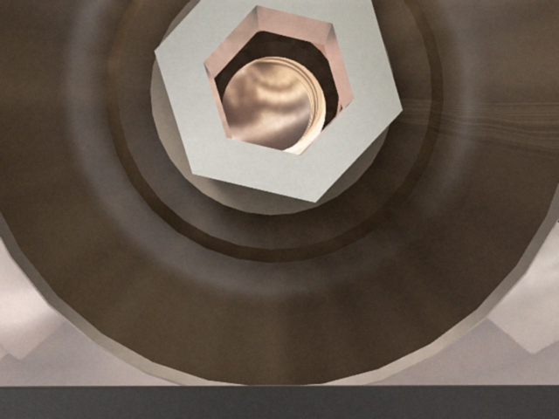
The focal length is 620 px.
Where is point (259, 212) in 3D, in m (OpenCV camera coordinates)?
(-0.002, 0.000, 0.072)

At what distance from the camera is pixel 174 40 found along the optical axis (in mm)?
60

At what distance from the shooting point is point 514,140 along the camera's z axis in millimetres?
76

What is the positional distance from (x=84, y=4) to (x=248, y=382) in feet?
0.17

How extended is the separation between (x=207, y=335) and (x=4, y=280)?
5.51 inches

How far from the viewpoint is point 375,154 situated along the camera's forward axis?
7.2 centimetres

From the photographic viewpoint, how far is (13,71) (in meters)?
0.07

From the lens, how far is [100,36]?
0.250 feet

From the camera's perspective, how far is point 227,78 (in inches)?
3.74

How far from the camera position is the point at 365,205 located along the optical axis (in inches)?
2.99

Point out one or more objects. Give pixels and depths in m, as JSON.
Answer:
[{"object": "silver nut", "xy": [207, 142], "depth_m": 0.061}]

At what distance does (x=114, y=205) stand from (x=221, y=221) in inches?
0.54

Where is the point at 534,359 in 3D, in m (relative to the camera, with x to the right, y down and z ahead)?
(0.078, 0.046, 0.189)

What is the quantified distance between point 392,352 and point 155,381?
12.0cm

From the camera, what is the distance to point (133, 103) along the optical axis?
0.07 m
